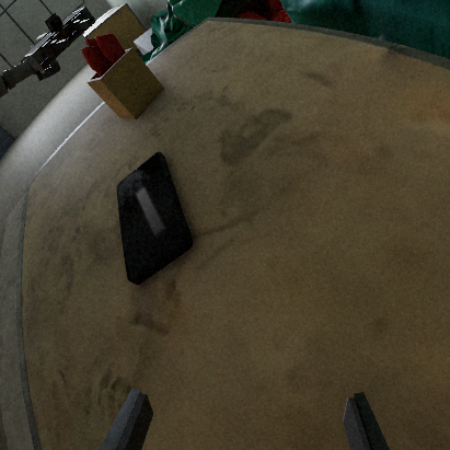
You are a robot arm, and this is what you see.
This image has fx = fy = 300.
With respect to the gripper, is the black phone @ <164, 231> located on the left or on the right?
Left.
With respect to the gripper, is the surface at <139, 253> located on the left or on the right?
Left.
How far ahead of the fingertips is the black phone @ <164, 231>, measured along the gripper's pointing direction?
~18.7 cm.
Which direction, up or down in its own view, must the hand go to point right at the black phone @ <164, 231>?
Up.
